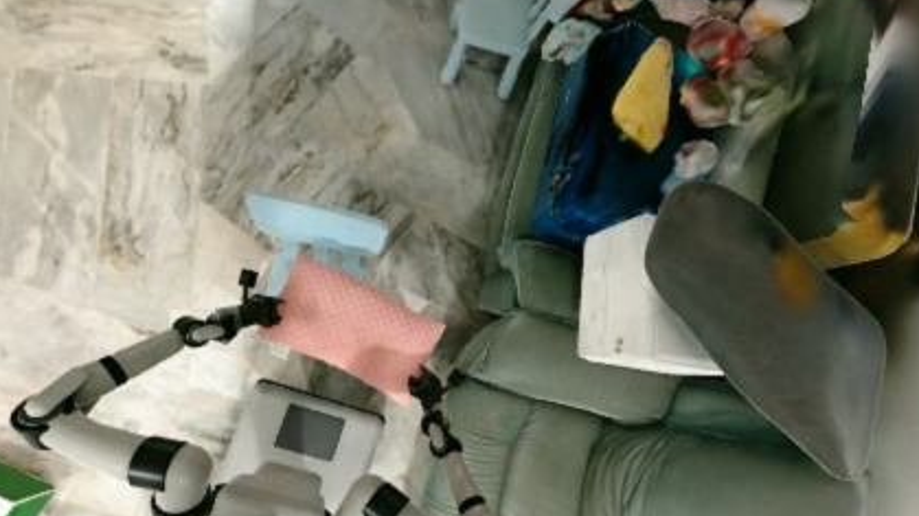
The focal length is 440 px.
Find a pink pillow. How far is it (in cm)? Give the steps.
Pixel: (378, 323)
Opposite edges: (335, 364), (370, 287)
Size in the image = √((370 - 335)² + (364 - 287)²) = 85 px
Real size ≈ 22.2 cm
Depth = focal length · real size / size in the image = 440 · 22.2 / 85 = 114.9 cm
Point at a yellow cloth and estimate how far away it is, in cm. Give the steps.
Pixel: (652, 102)
Opposite edges: (636, 144), (646, 52)
Size in the image = √((646 - 636)² + (144 - 52)²) = 93 px
Real size ≈ 26.0 cm
Depth = focal length · real size / size in the image = 440 · 26.0 / 93 = 123.0 cm
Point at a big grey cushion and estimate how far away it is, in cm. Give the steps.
Pixel: (788, 367)
Opposite edges: (659, 208), (875, 420)
Size in the image = √((875 - 659)² + (420 - 208)²) = 303 px
Real size ≈ 67.6 cm
Depth = focal length · real size / size in the image = 440 · 67.6 / 303 = 98.2 cm
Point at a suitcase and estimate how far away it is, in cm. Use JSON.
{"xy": [577, 203], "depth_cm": 123.1}
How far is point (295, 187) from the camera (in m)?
1.777
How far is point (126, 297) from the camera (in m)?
1.607
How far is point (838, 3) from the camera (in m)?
1.323
